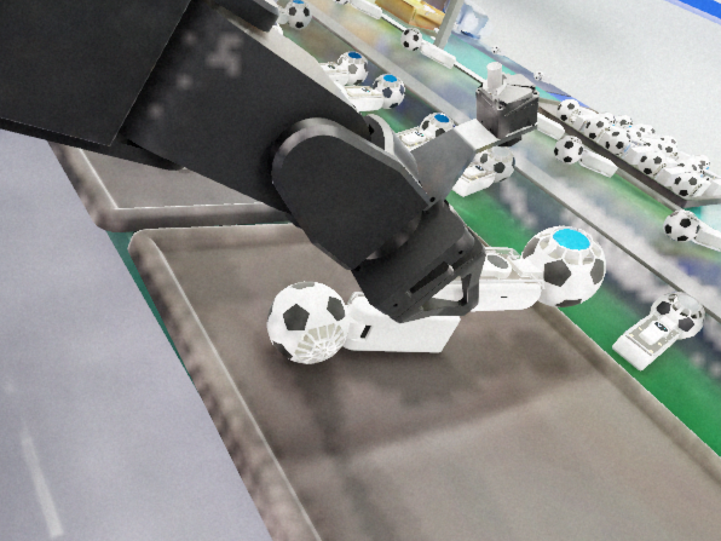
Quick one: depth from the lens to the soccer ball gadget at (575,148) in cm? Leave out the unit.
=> 121.8
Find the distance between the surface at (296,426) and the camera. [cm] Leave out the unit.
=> 37.7
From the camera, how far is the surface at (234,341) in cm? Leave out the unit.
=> 42.2
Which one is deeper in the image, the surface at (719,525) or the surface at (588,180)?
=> surface at (588,180)
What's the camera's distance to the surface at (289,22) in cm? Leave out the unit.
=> 131.2
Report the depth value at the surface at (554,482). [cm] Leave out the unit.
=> 42.2
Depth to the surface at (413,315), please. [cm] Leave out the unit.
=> 31.8
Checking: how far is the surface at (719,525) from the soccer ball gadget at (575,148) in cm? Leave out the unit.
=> 92.9
